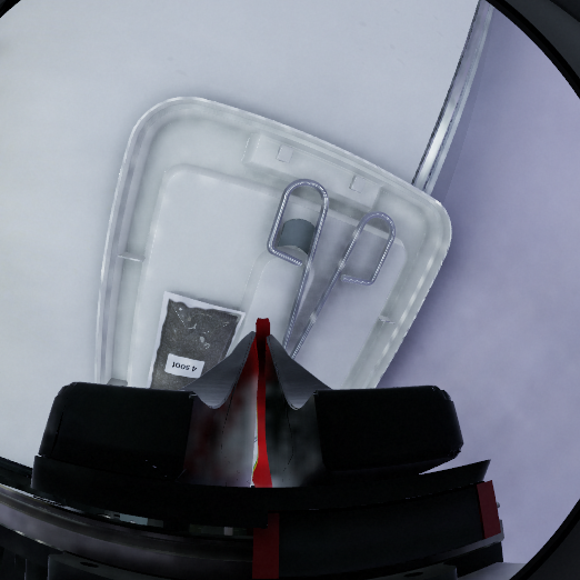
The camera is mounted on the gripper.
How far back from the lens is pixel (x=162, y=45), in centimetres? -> I'd say 13.1cm.
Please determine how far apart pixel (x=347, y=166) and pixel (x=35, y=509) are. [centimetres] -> Just about 19.9cm.
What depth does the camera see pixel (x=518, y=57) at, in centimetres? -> Roughly 17.0cm.
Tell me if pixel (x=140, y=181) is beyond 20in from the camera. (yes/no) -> no
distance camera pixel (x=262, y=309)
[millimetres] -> 196mm from the camera.
